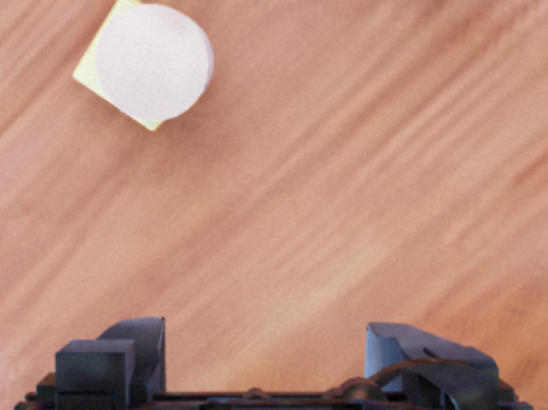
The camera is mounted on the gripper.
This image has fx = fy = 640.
(1) For this image, determine the depth of the white cylinder. (in centimetres)
Solution: 16.3
(2) For my lab report, what is the width of the white cylinder in centimetres?
Solution: 2.9
